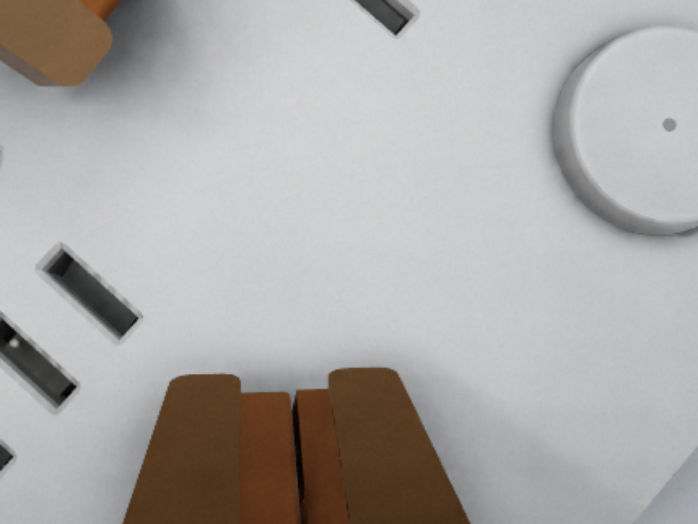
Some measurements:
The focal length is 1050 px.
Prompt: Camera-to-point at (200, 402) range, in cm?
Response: Approximately 6.1 centimeters.

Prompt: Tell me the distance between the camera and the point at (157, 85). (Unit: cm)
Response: Approximately 7.4 centimeters.

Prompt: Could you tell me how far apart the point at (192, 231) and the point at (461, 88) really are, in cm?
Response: Approximately 2.2 centimeters.

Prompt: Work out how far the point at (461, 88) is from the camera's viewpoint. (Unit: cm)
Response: Approximately 7.5 centimeters.

